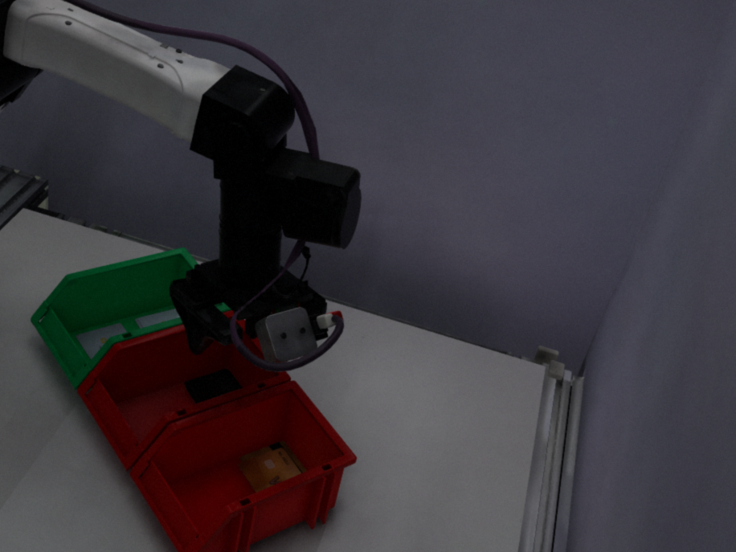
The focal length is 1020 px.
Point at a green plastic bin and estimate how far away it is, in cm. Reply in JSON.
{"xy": [87, 288], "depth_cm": 112.5}
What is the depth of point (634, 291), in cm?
113.3
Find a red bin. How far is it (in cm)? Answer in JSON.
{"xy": [198, 502], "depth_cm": 99.9}
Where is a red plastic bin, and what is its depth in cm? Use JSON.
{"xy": [132, 404], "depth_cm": 108.2}
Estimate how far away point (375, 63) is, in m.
1.19
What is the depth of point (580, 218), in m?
1.25
